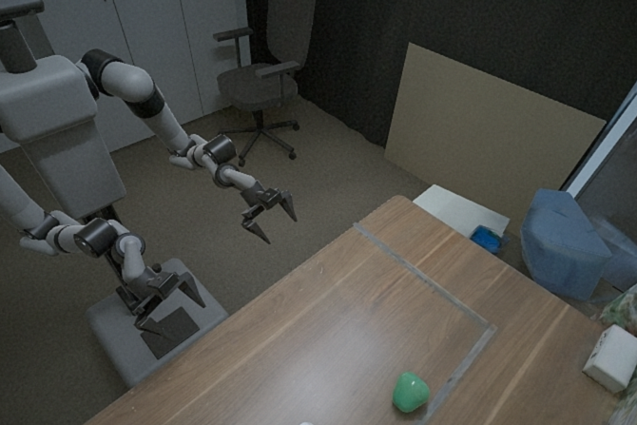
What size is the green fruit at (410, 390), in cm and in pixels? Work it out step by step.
Actual size ≈ 7.1 cm
Edges: (396, 405), (421, 380)
Size in the image = sqrt((421 - 396)^2 + (405 - 380)^2) = 35 px
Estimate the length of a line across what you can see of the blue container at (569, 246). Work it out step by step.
Actual size ≈ 41.4 cm
Edges: (523, 222), (606, 267)
Size in the image = sqrt((606 - 523)^2 + (267 - 222)^2) = 94 px
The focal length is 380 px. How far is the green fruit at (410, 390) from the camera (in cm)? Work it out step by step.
Distance from the camera = focal length * actual size / size in the image = 380 * 7.1 / 35 = 77.1 cm
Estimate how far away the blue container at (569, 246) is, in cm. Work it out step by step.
Distance from the camera = focal length * actual size / size in the image = 380 * 41.4 / 94 = 167.4 cm
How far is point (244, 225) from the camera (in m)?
0.932
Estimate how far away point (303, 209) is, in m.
2.401
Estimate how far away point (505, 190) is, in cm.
221.3
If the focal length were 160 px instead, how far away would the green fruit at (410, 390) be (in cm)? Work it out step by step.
Distance from the camera = focal length * actual size / size in the image = 160 * 7.1 / 35 = 32.5 cm
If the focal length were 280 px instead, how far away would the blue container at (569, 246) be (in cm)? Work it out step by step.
Distance from the camera = focal length * actual size / size in the image = 280 * 41.4 / 94 = 123.3 cm
